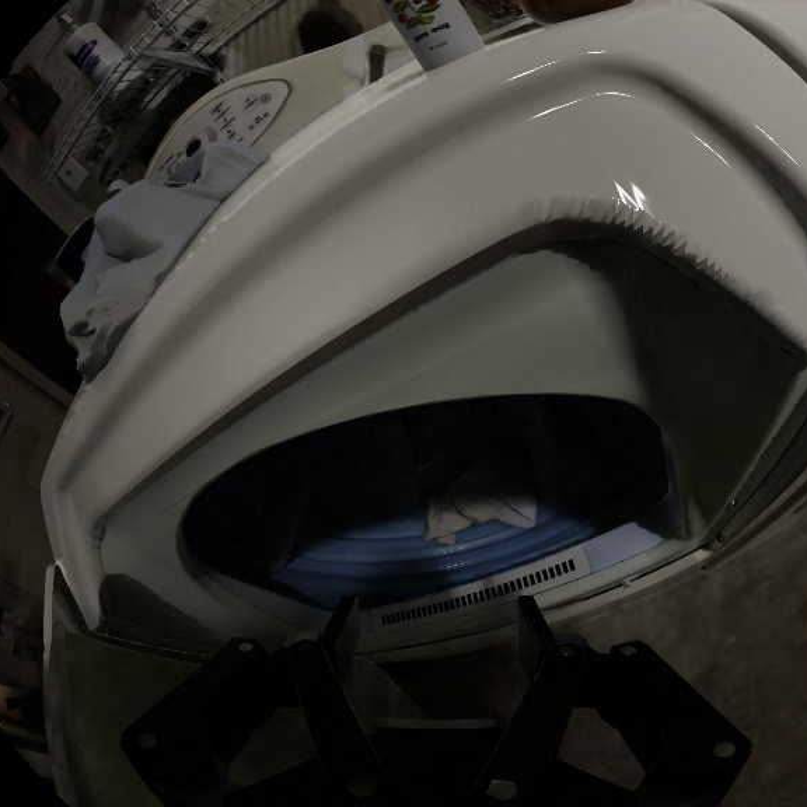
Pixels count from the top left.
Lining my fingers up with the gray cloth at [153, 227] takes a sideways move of 23.1 centimetres left.
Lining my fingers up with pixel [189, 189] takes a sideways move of 24.9 centimetres left.
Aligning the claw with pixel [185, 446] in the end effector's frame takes 13.3 centimetres left and 6.6 centimetres up.
